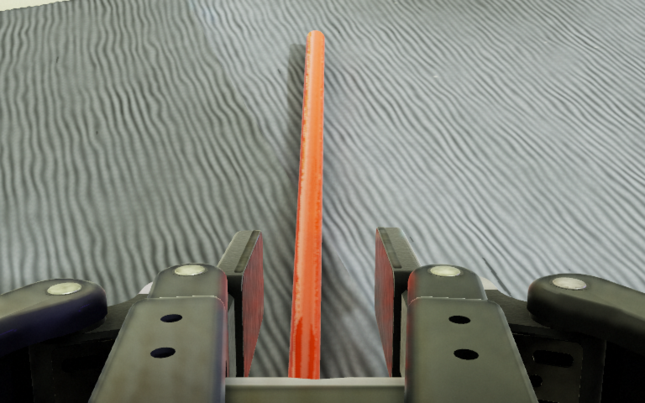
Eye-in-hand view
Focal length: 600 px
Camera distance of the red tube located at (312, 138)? 19.3 centimeters
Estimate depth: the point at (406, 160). 20.2 centimeters
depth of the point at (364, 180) 19.2 centimeters
